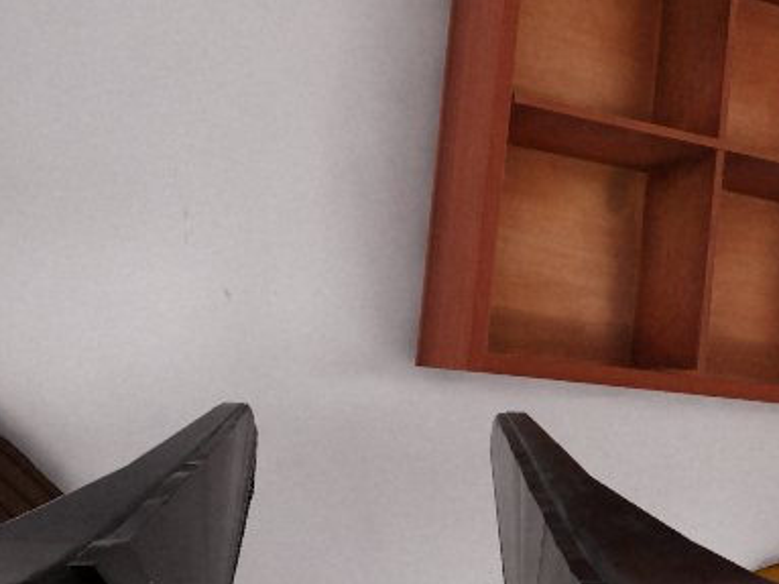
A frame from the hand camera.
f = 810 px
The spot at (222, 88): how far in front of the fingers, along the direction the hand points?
16.4 centimeters forward.

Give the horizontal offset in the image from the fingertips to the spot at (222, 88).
Around 6.4 centimeters left.

